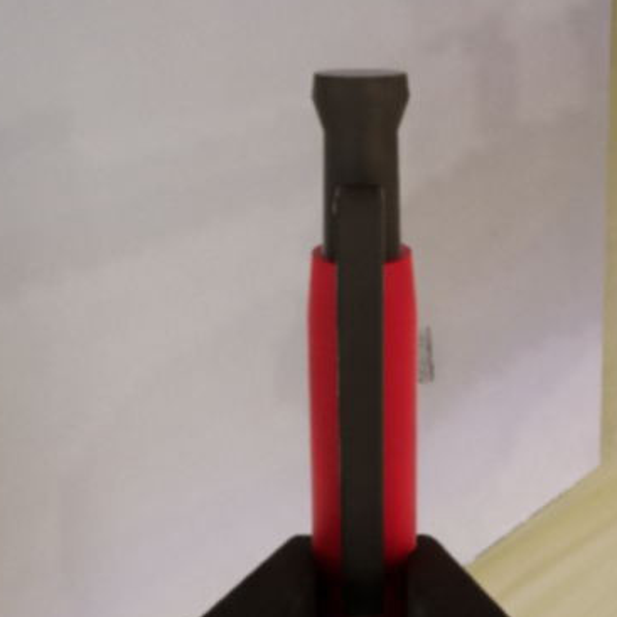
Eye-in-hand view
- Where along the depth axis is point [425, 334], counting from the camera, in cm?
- ~22.6 centimetres.
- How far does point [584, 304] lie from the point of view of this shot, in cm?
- ~27.8 centimetres.
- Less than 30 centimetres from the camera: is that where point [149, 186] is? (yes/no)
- Yes.
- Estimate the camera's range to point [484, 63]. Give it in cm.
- ~21.5 centimetres.
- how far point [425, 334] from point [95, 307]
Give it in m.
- ~0.091 metres.
